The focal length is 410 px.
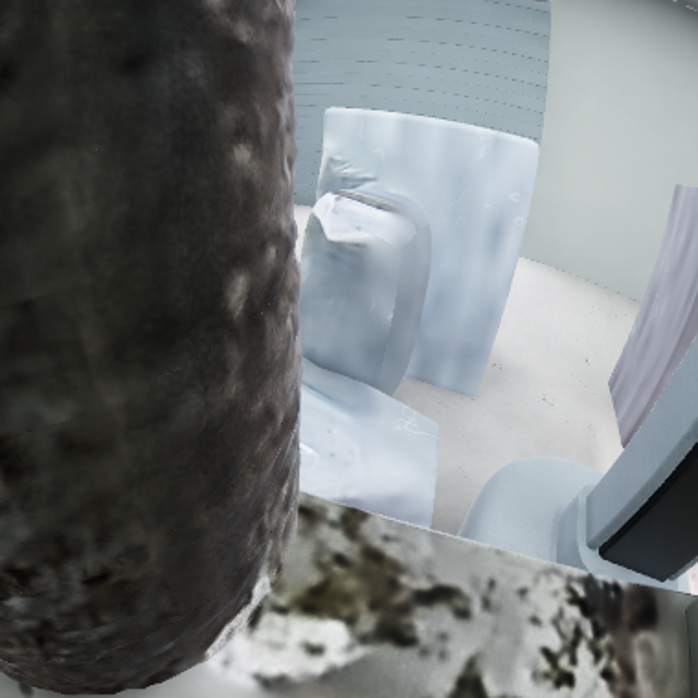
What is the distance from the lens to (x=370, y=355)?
3.189 feet

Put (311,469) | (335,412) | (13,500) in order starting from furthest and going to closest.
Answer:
1. (335,412)
2. (311,469)
3. (13,500)

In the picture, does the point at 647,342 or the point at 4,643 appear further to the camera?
the point at 647,342

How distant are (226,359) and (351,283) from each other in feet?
2.727

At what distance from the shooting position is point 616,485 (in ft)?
1.666

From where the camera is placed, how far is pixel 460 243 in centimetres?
122.2

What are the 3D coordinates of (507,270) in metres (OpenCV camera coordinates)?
(0.503, -0.248, 1.210)

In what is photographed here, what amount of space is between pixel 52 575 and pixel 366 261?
853mm

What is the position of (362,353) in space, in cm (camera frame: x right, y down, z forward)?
(3.3, 1.1, 97.0)

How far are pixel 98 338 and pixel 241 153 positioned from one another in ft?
0.152

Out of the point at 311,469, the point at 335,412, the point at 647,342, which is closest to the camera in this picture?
the point at 311,469

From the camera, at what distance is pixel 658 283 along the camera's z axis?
1.336 metres

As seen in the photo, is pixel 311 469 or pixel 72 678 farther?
pixel 311 469

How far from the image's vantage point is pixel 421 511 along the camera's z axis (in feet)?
2.033

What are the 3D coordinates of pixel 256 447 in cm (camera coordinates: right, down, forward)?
(-2.4, 2.6, 10.4)

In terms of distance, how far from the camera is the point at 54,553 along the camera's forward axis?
60mm

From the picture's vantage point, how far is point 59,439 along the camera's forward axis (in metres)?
0.054

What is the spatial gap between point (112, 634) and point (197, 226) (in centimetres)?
10.9

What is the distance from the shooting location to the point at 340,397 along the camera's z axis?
0.911m

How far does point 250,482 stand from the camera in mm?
103

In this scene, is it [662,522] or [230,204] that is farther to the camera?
[662,522]

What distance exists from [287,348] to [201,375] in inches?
1.63

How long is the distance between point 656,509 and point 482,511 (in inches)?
13.32
